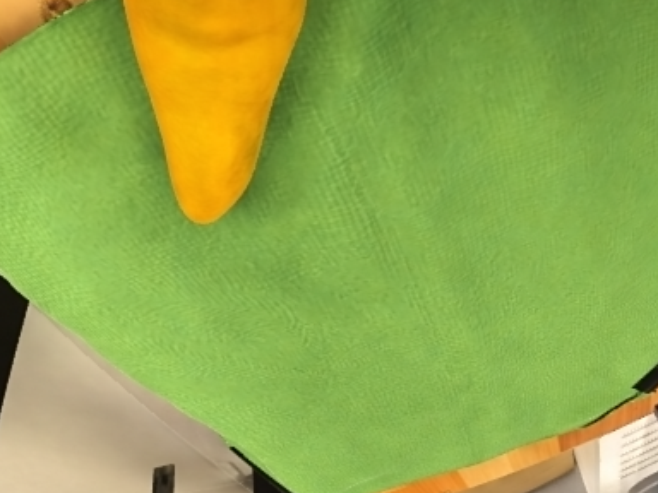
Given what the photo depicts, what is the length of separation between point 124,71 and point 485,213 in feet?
0.371

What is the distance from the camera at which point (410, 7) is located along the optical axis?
0.130m

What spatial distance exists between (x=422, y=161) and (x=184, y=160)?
65mm

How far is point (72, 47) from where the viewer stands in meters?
0.123

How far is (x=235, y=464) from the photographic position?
1.507 metres

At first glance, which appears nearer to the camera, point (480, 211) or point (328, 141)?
point (328, 141)

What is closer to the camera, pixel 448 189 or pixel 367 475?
pixel 448 189

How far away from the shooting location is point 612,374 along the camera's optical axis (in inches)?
10.60

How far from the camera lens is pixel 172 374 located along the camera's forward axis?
8.47 inches

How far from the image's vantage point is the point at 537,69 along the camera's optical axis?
5.76 inches

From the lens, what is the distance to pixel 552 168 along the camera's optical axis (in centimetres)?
17.2

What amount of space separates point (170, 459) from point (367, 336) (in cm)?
141.1

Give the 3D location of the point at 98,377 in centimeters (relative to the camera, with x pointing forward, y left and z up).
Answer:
(117.1, 47.1, -28.3)

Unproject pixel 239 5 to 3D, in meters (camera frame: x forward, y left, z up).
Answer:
(0.093, 0.014, 0.040)

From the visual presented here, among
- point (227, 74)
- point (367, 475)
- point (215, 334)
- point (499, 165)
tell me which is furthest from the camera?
point (367, 475)

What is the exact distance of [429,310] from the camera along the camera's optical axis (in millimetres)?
203
